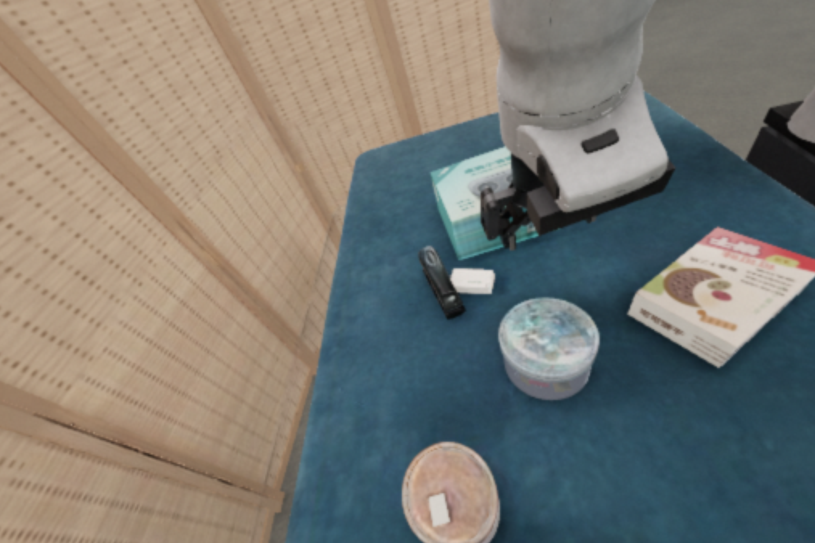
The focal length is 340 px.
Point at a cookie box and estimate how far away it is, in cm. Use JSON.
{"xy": [696, 288], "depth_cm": 37.6}
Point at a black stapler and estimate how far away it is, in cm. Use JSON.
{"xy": [436, 281], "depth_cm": 49.2}
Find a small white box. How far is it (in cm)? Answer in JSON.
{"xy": [475, 278], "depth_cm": 51.5}
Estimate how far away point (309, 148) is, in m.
1.196
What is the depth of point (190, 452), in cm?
82.1
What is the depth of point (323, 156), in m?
1.230
